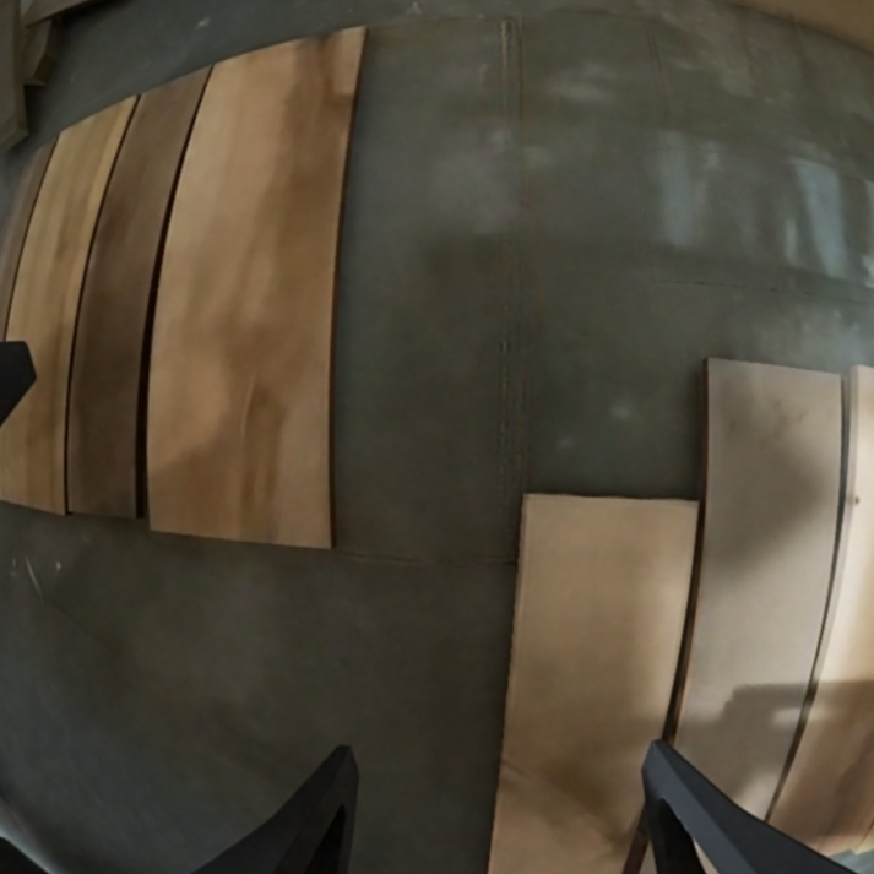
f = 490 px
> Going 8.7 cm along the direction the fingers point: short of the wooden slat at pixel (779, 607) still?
No.
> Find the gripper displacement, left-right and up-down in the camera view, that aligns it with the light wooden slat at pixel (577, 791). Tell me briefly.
Just 2.9 cm right and 5.2 cm down.
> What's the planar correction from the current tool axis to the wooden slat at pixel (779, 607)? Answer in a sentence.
I'd say 9.3 cm right and 1.4 cm up.
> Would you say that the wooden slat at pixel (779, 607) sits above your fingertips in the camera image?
Yes.
